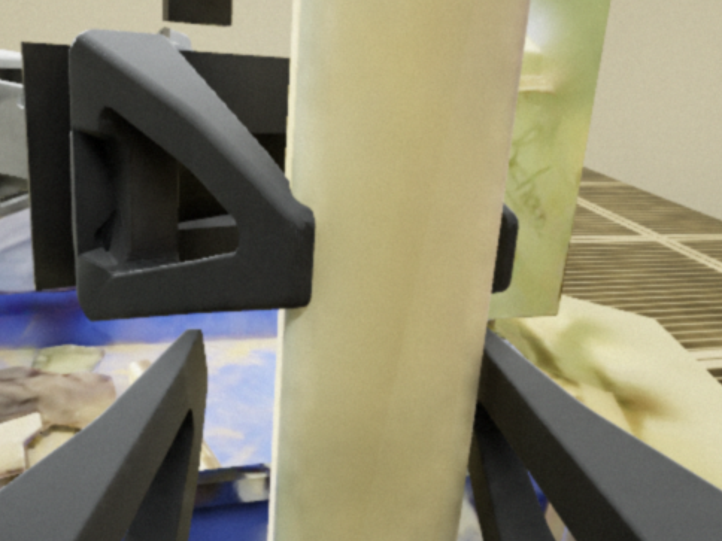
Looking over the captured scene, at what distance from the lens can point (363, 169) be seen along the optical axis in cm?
8.4

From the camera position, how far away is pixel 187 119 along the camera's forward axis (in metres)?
0.101

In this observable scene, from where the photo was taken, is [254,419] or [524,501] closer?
[524,501]

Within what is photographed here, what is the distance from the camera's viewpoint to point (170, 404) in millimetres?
90

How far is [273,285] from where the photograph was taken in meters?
0.089

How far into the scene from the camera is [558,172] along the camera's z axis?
509mm

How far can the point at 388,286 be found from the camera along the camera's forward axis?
91 mm

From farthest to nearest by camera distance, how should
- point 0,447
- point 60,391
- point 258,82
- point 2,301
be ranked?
point 2,301 > point 60,391 > point 0,447 > point 258,82

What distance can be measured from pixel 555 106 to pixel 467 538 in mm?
339

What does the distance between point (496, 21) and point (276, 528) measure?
0.088 metres

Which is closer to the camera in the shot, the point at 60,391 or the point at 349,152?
the point at 349,152

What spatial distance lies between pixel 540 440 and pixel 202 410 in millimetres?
63

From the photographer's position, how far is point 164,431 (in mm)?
87

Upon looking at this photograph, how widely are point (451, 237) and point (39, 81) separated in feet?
0.376

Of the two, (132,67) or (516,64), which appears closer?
(516,64)

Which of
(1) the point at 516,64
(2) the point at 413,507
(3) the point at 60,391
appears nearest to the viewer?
(1) the point at 516,64

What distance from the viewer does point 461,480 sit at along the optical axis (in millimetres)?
104

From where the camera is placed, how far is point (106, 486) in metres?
0.066

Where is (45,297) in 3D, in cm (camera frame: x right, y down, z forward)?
(-37.9, 3.2, 68.7)

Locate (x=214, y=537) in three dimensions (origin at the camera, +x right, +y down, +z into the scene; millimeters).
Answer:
(-98, 176, 405)

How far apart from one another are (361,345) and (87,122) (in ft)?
0.253

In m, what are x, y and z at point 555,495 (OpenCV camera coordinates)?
(0.023, 0.027, 0.077)
